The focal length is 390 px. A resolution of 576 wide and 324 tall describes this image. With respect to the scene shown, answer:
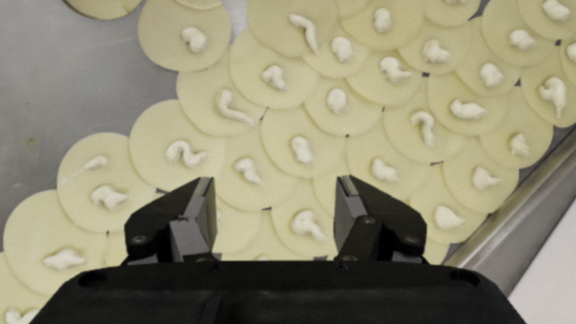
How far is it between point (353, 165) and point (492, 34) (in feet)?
0.674

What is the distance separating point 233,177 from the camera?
0.370 m

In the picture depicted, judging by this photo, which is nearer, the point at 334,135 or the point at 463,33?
the point at 334,135

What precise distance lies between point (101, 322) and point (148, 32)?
0.353m

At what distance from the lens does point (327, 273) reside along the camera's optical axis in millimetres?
76

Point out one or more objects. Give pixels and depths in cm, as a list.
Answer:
- yellow filled dough wrapper (190,15): 37.5 cm

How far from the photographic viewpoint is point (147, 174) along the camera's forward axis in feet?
1.171

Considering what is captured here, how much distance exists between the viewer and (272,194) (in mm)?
374

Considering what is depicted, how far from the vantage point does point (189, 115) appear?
0.367m

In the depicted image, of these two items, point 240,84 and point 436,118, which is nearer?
point 240,84

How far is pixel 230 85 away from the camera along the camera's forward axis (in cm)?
37.6

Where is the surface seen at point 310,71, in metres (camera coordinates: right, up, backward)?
(0.022, 0.088, -0.389)

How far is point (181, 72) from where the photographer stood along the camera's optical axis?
370 mm

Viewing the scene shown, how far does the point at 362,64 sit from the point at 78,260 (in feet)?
1.054

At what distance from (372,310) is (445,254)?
369 millimetres

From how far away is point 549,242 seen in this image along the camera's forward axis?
1.300 ft

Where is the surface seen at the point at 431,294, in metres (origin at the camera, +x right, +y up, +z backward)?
(0.025, -0.023, -0.070)

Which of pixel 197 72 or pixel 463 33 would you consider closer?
pixel 197 72
